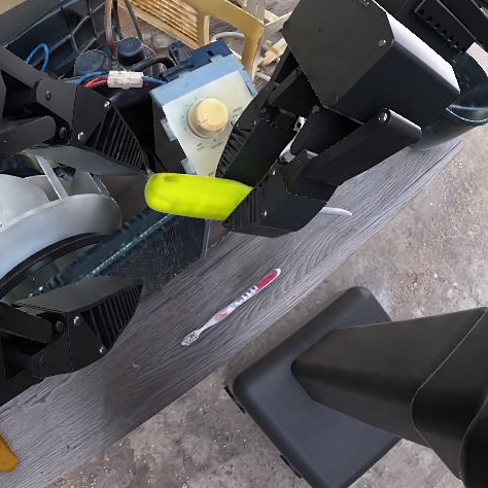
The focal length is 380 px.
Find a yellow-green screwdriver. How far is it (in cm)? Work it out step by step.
Pixel: (206, 194)
Edge pixels: (195, 216), (200, 176)
Span in the image = sqrt((200 - 195)**2 + (216 - 176)**2) = 40 px
True span ~ 2.4 cm
Depth = focal length * true span / span in the image = 380 * 2.4 / 40 = 22.8 cm
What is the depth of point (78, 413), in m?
0.405
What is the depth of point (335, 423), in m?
0.853
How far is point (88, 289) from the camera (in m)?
0.143
